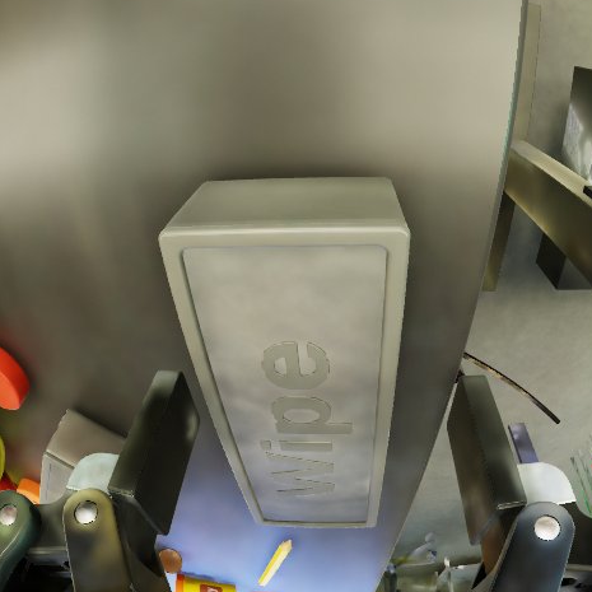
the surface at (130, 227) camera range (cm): 10.7
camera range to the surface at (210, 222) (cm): 7.4
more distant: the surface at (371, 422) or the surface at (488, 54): surface at (371, 422)
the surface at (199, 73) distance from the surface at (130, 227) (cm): 4.7
